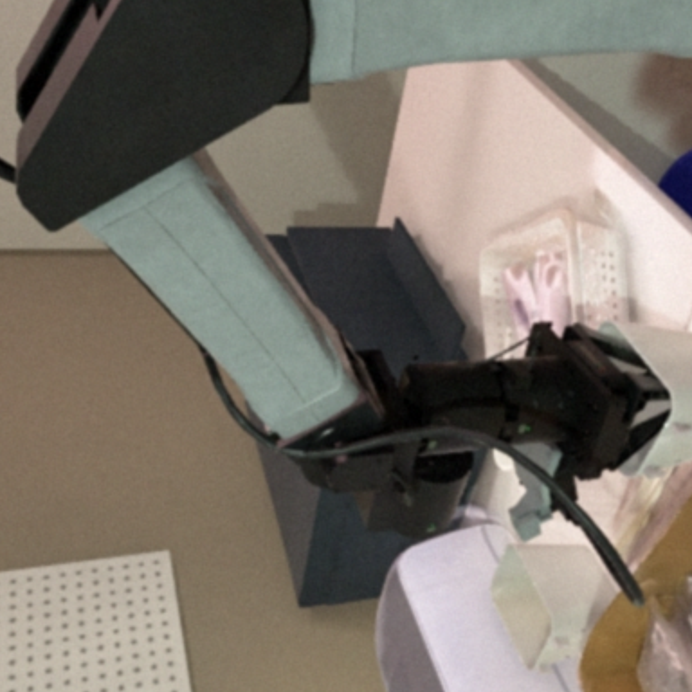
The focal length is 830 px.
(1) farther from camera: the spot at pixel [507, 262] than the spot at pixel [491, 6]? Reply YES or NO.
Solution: YES
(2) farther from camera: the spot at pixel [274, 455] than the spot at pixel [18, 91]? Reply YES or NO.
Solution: YES
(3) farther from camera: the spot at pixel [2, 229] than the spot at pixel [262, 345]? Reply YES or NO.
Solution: YES
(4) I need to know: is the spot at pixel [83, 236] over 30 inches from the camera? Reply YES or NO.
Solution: YES
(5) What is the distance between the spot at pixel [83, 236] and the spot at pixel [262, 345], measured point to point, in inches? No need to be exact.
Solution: 50
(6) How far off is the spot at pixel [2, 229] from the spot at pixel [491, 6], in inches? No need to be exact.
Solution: 54
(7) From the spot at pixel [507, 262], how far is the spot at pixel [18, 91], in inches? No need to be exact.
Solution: 21
